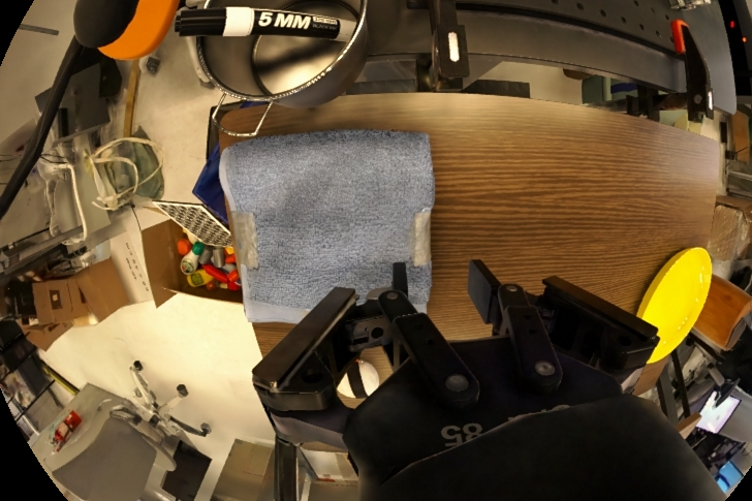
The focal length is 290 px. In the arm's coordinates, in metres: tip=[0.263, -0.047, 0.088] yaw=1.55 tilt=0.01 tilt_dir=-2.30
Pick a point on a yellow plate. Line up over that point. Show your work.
Yellow plate: pixel (689, 284)
Spot straight below the gripper: (423, 240)
Error right in the image ≈ 0.415 m
Error up in the image ≈ -0.088 m
Image right, in the arm's axes = (cos(yaw), sin(yaw)) = (cos(1.55), sin(1.55)) = (0.021, 1.000)
Image up, in the arm's axes = (-sin(yaw), cos(yaw)) = (-1.000, 0.021)
Move = error right · image right + error up · image up = 0.415 · (0.021, 1.000) + (-0.088) · (-1.000, 0.021) = (0.097, 0.413) m
New position = tip + move = (0.263, -0.047) + (0.097, 0.413) = (0.360, 0.366) m
Length of the move = √(0.097² + 0.413²) = 0.424 m
Lined up already (within 0.02 m)? 0.424 ≥ 0.02, so no
